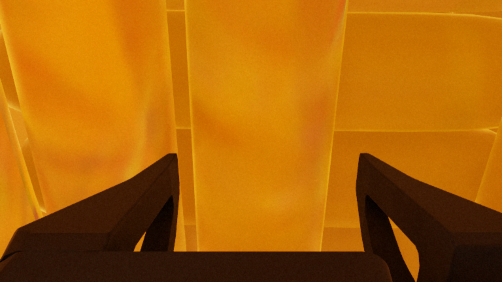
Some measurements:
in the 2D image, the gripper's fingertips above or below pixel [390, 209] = above
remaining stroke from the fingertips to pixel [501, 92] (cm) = 5.4
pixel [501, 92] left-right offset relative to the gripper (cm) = right by 9.4
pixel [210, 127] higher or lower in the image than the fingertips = higher
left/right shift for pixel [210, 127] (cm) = left by 1.9
